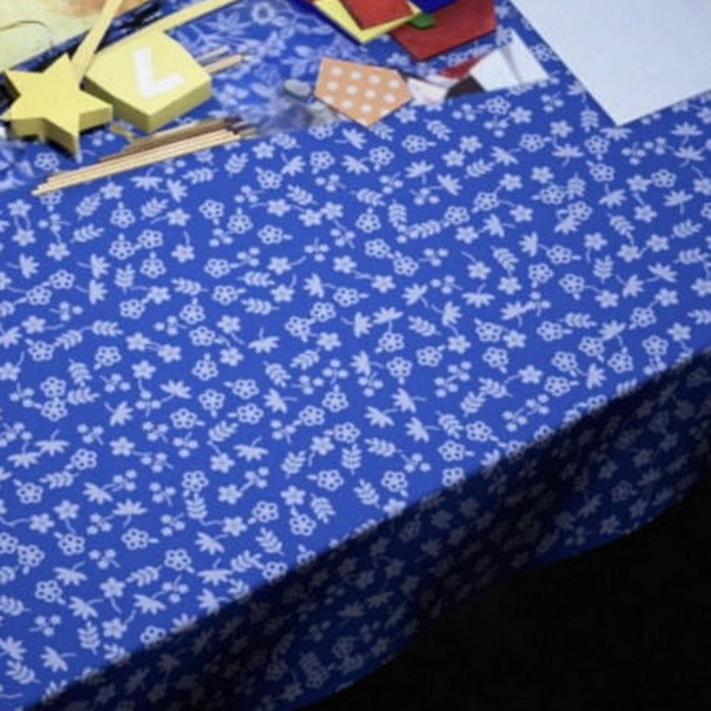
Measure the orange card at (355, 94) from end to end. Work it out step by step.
Actual span ≈ 7.3 cm
Edge pixels: (316, 87), (406, 103)
Span in the image = √((406 − 316)² + (103 − 87)²) = 91 px
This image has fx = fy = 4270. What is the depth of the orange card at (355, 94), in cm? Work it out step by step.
Depth = focal length × actual span / span in the image = 4270 × 7.3 / 91 = 342.5 cm
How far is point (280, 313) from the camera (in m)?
3.242
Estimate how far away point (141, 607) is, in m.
3.046
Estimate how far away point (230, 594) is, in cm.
305.7
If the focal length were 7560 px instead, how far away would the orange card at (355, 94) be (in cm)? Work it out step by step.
Depth = focal length × actual span / span in the image = 7560 × 7.3 / 91 = 606.5 cm
